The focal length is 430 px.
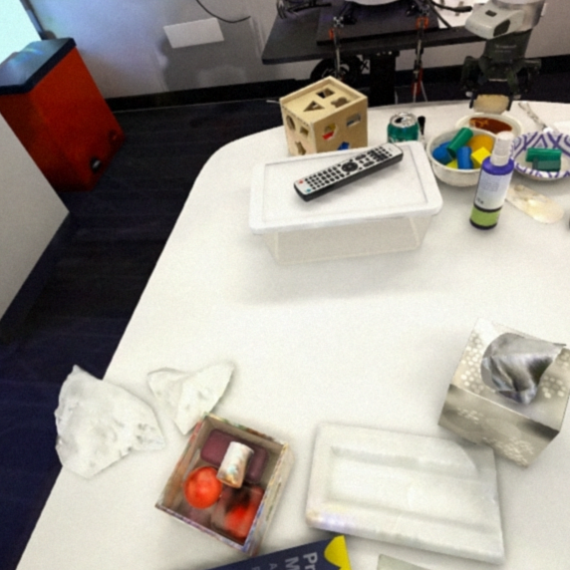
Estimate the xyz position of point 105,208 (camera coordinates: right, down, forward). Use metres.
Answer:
(-0.965, -0.409, 2.300)

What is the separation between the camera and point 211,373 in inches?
27.04

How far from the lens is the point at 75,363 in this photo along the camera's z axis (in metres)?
1.703

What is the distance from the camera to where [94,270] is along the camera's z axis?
6.609 ft

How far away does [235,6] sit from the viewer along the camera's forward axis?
234.9 cm

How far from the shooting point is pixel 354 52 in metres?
1.067

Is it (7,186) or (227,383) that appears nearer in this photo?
(227,383)

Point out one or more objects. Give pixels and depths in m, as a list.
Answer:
- lidded plastic bin (391, 235): 0.777 m
- white rectangular slab (368, 468): 0.580 m
- grey tissue box (504, 411): 0.494 m
- white crumpled paper towels (200, 388): 0.679 m
- wooden shape sorter cube (327, 111): 0.927 m

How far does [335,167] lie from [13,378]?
5.225 feet

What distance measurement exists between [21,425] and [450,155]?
165.5 cm

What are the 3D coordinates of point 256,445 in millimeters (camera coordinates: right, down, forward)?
(-39, 220, 601)

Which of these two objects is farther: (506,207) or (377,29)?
(377,29)

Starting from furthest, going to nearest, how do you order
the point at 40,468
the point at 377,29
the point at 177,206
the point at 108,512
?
the point at 177,206 → the point at 40,468 → the point at 377,29 → the point at 108,512

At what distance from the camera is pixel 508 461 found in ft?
1.888

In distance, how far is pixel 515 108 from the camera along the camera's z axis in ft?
3.433

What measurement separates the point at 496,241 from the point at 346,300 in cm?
30.3

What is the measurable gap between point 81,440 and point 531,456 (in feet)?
2.060

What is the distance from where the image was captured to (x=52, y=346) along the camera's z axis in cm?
177.3
